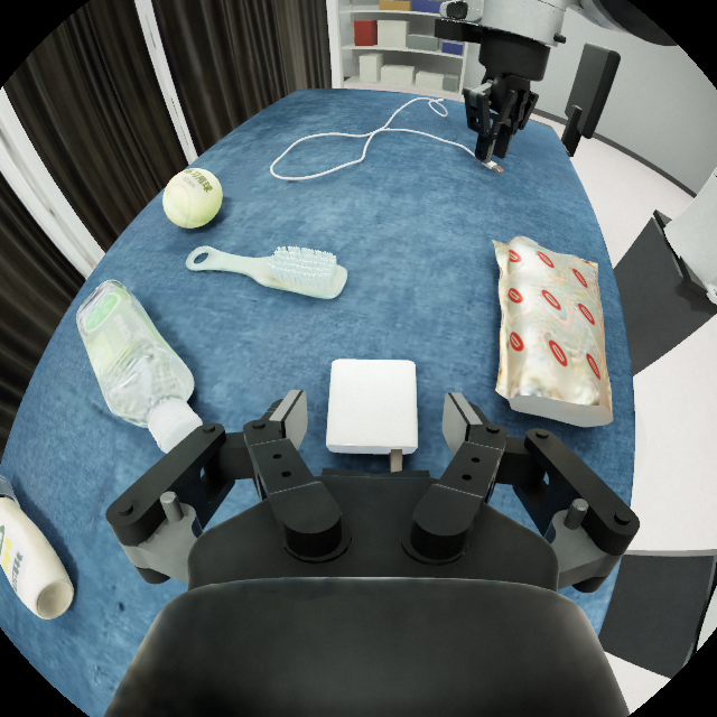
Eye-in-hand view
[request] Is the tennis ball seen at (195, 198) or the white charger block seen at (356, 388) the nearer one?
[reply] the white charger block
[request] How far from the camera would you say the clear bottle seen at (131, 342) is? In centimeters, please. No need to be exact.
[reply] 16 centimeters
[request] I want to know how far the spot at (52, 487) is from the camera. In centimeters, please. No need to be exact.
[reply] 16 centimeters
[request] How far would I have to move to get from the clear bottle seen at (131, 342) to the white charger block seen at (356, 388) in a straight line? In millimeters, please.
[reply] 145 millimeters
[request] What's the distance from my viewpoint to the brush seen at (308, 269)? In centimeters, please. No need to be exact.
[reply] 22 centimeters
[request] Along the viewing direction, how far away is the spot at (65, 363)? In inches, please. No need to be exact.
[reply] 9 inches
